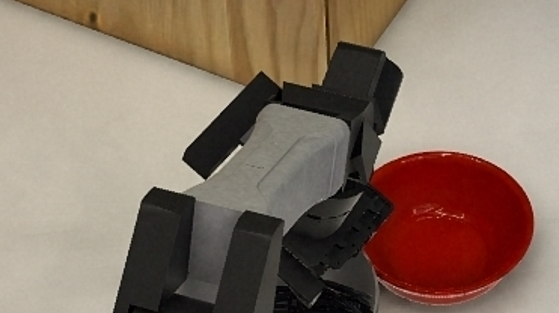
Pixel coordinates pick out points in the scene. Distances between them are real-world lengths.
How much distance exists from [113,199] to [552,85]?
1.397 ft

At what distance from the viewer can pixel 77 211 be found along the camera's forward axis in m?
2.08

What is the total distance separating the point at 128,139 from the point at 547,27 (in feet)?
1.37

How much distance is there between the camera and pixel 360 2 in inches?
84.09

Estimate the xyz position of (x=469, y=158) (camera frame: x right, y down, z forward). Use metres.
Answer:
(0.168, 0.002, 2.036)

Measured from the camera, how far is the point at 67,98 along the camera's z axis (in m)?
2.18

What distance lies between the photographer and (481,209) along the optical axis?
6.698ft

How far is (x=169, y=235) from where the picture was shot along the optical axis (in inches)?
57.14

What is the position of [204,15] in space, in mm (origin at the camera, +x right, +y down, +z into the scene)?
(-70, -130, 2132)

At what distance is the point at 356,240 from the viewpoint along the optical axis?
5.937 ft

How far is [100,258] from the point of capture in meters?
2.04

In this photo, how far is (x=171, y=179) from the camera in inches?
82.77

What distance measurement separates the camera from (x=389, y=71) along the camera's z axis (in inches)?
68.54

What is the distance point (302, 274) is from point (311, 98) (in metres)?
0.21

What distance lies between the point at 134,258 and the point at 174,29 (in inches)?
29.01

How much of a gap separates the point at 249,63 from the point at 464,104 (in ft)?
0.67

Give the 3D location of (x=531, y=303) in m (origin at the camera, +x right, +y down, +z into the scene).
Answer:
(0.218, 0.127, 1.990)
